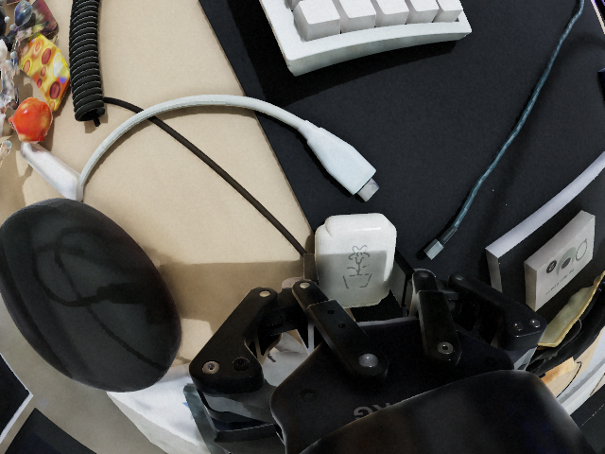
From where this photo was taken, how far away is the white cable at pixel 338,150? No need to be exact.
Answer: 0.14 m.
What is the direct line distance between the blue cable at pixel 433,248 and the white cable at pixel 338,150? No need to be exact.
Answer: 0.09 m.
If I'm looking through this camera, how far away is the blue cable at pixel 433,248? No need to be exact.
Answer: 0.15 m.
